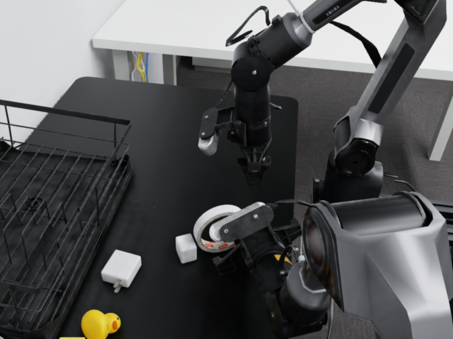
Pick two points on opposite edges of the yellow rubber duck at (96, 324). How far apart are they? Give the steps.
Actual size ≈ 5.5 cm
Endpoints: (81, 324), (120, 324)
Apparent size = 120 - 81 = 39 px
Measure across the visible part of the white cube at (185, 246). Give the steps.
Actual size ≈ 4.5 cm
Endpoints: (182, 235), (189, 261)
Apparent size = √((189 - 182)² + (261 - 235)²) = 27 px
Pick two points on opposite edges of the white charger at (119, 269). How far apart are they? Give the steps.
Actual size ≈ 5.0 cm
Endpoints: (107, 261), (133, 278)
Apparent size = √((133 - 107)² + (278 - 261)²) = 31 px
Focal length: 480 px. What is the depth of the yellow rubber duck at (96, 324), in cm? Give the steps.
Depth = focal length × actual size / apparent size = 480 × 5.5 / 39 = 67.7 cm
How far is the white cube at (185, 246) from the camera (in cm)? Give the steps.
Depth = focal length × actual size / apparent size = 480 × 4.5 / 27 = 80.0 cm
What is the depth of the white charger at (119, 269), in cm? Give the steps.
Depth = focal length × actual size / apparent size = 480 × 5.0 / 31 = 77.4 cm
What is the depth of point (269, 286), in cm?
62.8
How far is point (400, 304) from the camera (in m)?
0.320
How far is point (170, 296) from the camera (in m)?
0.758
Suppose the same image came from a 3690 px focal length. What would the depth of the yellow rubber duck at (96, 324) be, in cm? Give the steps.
Depth = focal length × actual size / apparent size = 3690 × 5.5 / 39 = 520.4 cm
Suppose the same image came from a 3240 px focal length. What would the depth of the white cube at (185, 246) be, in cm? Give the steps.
Depth = focal length × actual size / apparent size = 3240 × 4.5 / 27 = 540.0 cm
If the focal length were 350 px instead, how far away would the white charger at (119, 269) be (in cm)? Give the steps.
Depth = focal length × actual size / apparent size = 350 × 5.0 / 31 = 56.5 cm
